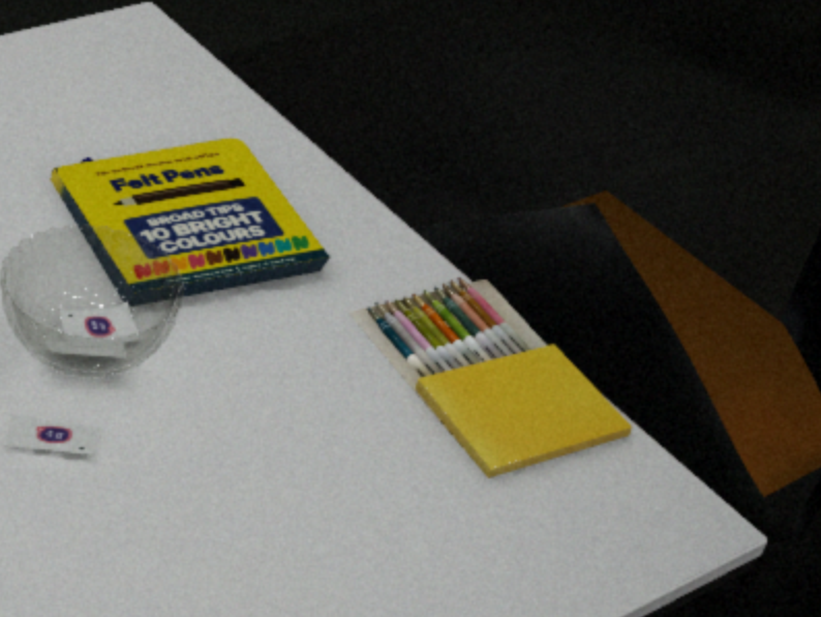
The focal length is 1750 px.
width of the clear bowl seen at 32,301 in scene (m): 0.12
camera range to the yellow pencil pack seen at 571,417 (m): 1.22
